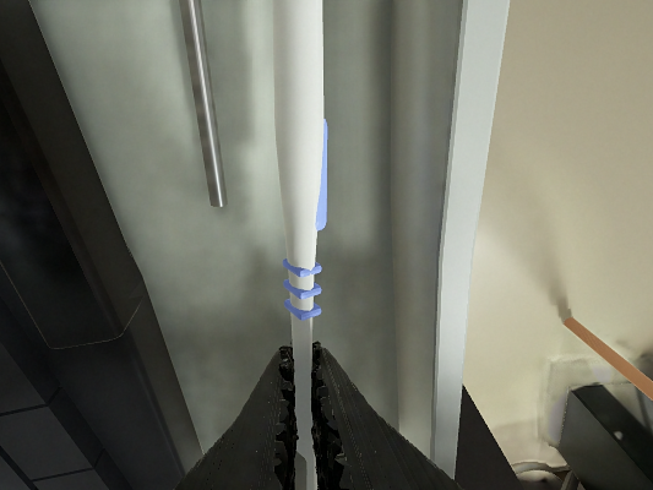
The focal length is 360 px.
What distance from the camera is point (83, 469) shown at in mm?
93

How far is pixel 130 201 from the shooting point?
0.09 meters

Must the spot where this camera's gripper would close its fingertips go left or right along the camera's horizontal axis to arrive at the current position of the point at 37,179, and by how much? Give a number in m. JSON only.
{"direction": "left", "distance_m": 0.047}

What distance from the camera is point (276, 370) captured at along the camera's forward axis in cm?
7.7

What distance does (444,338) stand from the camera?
2.75 inches

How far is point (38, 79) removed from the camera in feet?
0.22

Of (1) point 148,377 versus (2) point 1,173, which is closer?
(2) point 1,173

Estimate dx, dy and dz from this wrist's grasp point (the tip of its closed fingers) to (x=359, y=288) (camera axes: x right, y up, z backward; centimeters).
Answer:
(1.6, 1.9, -0.9)

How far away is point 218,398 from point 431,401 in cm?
7.2

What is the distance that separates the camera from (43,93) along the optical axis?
0.220 feet

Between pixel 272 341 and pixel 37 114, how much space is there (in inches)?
3.12

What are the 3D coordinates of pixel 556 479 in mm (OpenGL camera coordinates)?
(793, -808, -1254)

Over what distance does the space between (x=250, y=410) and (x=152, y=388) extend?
47 millimetres

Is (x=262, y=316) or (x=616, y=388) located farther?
(x=616, y=388)

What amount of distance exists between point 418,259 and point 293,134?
35mm

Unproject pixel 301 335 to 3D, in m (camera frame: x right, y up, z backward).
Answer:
(-0.005, -0.020, -0.078)

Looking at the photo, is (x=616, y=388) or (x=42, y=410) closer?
(x=42, y=410)

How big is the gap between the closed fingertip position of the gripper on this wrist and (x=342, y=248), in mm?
33

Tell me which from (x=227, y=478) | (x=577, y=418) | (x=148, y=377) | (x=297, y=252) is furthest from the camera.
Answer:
(x=577, y=418)

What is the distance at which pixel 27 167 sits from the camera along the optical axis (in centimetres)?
6.3

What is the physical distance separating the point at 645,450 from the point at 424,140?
1299 mm

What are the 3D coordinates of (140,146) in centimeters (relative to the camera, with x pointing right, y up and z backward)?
(-4.4, 2.3, -8.3)

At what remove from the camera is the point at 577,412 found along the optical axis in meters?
1.12

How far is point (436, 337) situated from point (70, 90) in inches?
3.68

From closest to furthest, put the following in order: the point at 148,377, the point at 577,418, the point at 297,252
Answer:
1. the point at 297,252
2. the point at 148,377
3. the point at 577,418

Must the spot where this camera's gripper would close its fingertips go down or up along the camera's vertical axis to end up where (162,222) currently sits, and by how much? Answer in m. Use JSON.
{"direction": "up", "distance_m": 0.038}

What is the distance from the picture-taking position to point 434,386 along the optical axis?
0.08 m
